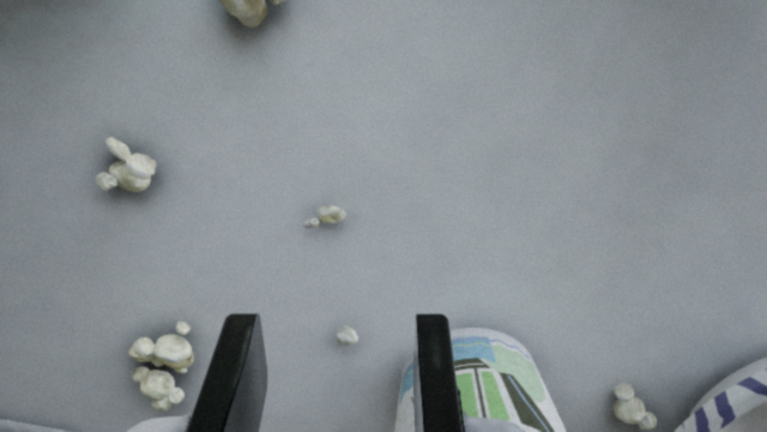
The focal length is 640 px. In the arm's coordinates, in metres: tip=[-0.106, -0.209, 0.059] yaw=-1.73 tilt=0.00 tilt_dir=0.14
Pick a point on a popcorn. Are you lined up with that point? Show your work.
Popcorn: pixel (635, 412)
Where the gripper would land: (355, 151)
Gap right in the image ≈ 0.122 m
Gap up in the image ≈ -0.120 m
Image right, in the arm's axes = (cos(yaw), sin(yaw)) = (cos(-1.73), sin(-1.73)) = (-0.159, -0.987)
Image up, in the arm's axes = (-sin(yaw), cos(yaw)) = (0.987, -0.159)
Move = gap right * image right + gap up * image up = 0.122 * (-0.159, -0.987) + (-0.120) * (0.987, -0.159) = (-0.138, -0.101) m
Target = tip + move = (-0.106, -0.209) + (-0.138, -0.101) = (-0.244, -0.310) m
Distance to move = sqrt((-0.138)^2 + (-0.101)^2) = 0.171 m
Lined up (within 0.02 m)? 0.171 >= 0.02, so no
